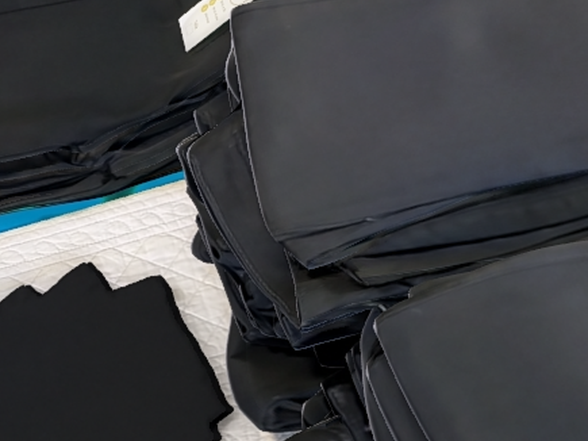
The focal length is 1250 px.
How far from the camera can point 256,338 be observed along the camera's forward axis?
37.34 inches

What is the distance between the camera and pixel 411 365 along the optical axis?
673mm

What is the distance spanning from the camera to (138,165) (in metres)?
1.092

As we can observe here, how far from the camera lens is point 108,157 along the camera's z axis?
3.618ft

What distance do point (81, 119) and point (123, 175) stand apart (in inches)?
2.38

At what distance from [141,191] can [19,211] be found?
0.358ft

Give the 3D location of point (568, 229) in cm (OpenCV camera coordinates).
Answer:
(16.7, 0.5, 76.1)

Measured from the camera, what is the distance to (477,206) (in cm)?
76.3

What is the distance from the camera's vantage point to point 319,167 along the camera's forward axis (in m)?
0.761

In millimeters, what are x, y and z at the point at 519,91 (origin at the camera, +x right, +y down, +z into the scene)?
(141, -81, 780)

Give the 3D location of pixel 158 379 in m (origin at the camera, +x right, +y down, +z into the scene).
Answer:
(-0.105, 0.123, 0.965)

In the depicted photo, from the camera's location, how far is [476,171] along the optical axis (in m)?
0.762

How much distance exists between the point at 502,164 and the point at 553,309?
4.90 inches

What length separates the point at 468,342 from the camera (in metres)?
0.667

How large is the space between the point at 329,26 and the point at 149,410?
1.120 ft

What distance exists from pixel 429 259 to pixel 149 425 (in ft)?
0.989

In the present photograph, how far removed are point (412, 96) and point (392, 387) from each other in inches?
7.43

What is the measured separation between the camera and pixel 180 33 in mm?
1170
